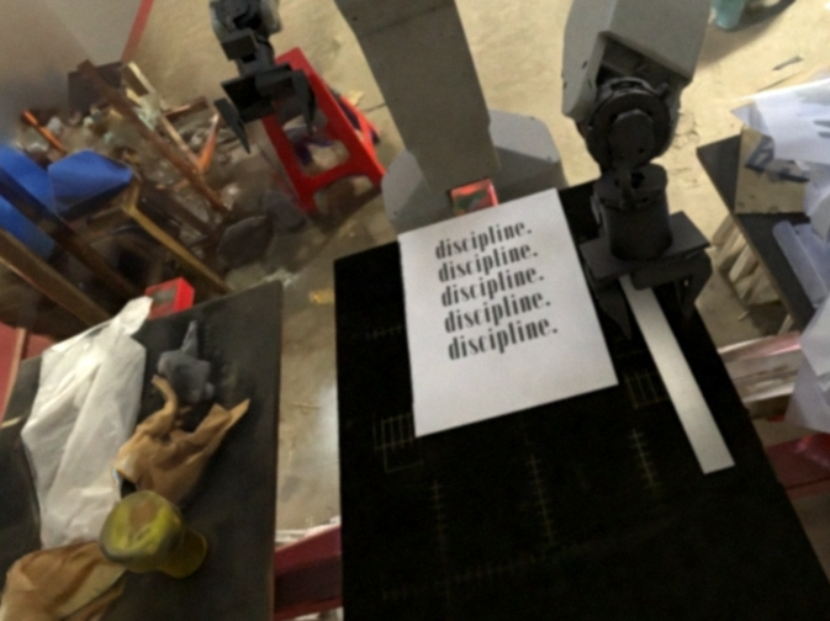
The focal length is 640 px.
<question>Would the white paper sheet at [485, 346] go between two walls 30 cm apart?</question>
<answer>Yes</answer>
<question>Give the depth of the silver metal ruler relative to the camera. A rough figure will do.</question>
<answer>I'd say 61 cm.</answer>
